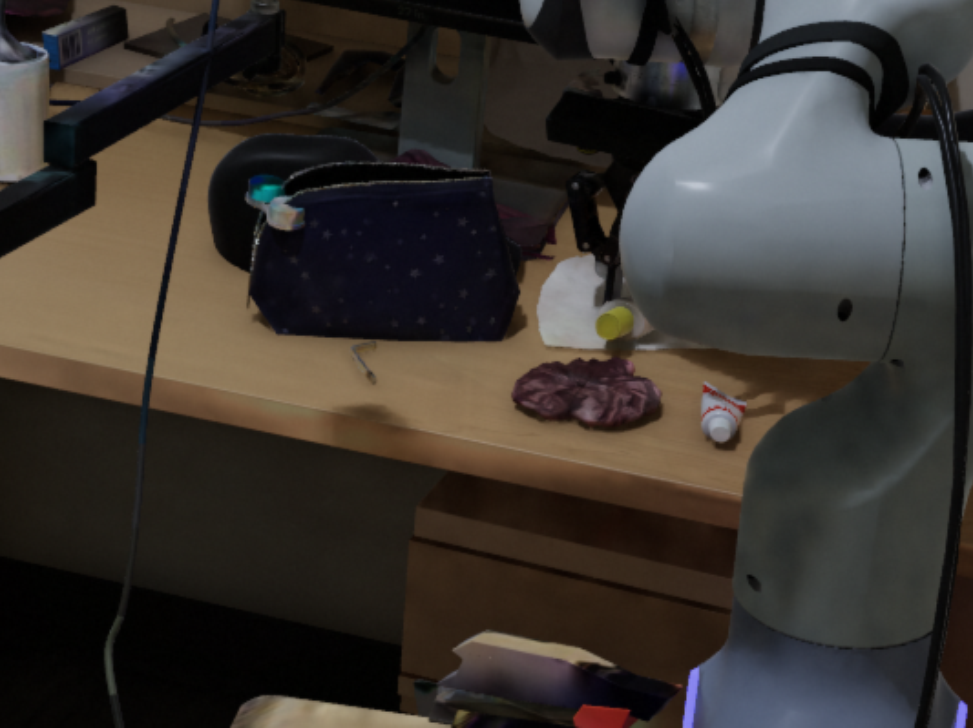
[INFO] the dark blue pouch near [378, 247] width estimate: 0.13 metres
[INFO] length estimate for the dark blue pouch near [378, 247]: 0.19 metres
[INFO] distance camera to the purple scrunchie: 1.96 metres
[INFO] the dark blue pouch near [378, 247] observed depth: 2.02 metres
